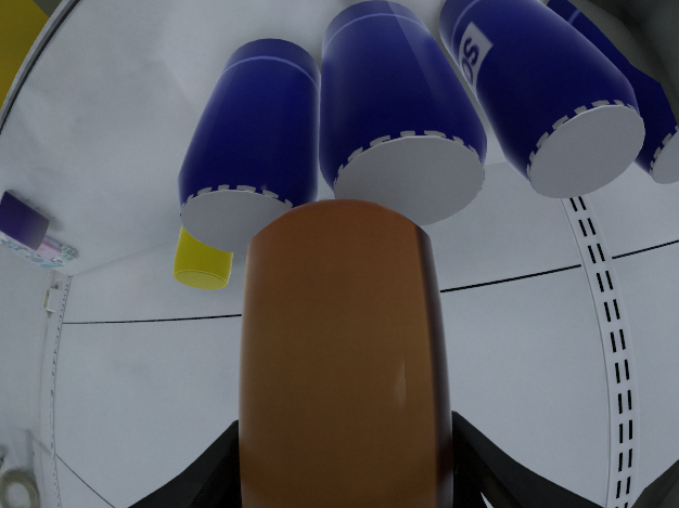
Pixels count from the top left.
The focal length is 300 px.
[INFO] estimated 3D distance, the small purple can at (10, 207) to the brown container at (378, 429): 468 millimeters
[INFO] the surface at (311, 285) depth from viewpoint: 69 millimeters
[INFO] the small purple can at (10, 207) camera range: 213 millimeters
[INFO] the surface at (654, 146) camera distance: 69 millimeters
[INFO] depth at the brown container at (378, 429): 55 millimeters
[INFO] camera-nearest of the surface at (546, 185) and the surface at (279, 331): the surface at (279, 331)
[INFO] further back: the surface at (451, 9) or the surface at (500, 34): the surface at (451, 9)
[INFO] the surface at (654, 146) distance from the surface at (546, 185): 60 millimeters
